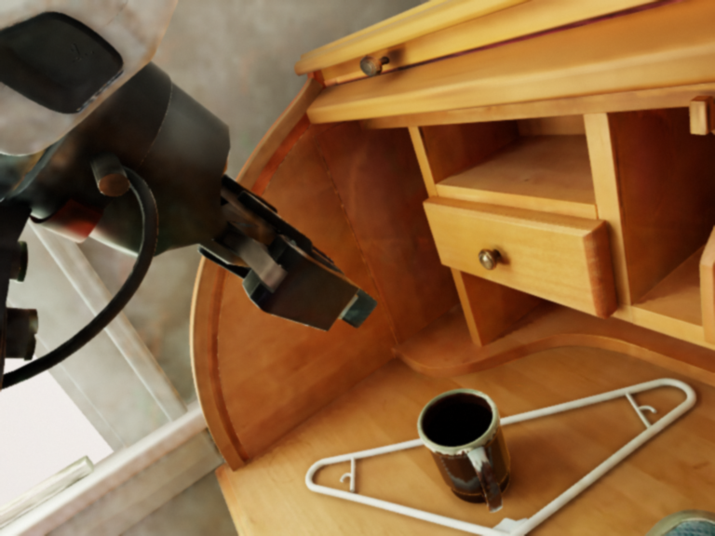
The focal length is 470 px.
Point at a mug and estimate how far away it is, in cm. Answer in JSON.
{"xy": [468, 434], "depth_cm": 48.6}
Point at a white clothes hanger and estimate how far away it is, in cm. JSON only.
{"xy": [511, 529], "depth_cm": 41.0}
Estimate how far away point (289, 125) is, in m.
0.54
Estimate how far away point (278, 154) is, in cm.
54.1
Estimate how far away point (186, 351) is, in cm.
60.8
